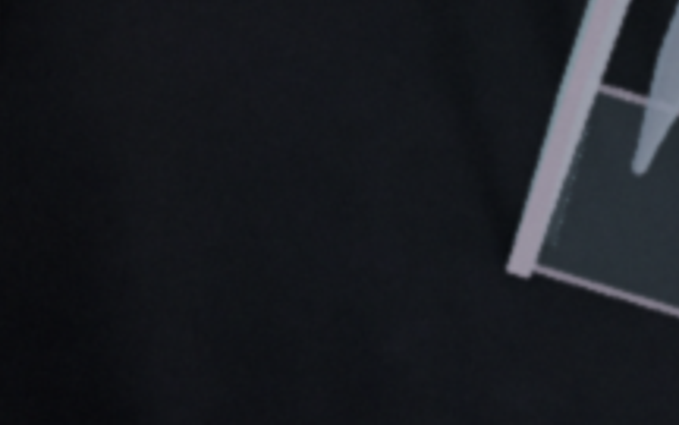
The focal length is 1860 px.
> how far is it pixel (614,369) to pixel (608,306)
(in millimetres) Tell me briefly.
Around 14 mm, point to point.
> What's the straight distance from pixel (67,278) over to pixel (158,187), in millimetres? Tell me briefly.
Approximately 28 mm.
> Estimate how far from the lens pixel (444,212) is. (in millimetres) Tell me briefly.
Around 396 mm.
> If I drew a straight line from pixel (33,17) to pixel (183,127), how long would it be, in millimetres? Tell me briefly.
Estimated: 43 mm.
> what depth is pixel (33,17) at
(in millimetres) Tell me briefly.
410 mm from the camera.
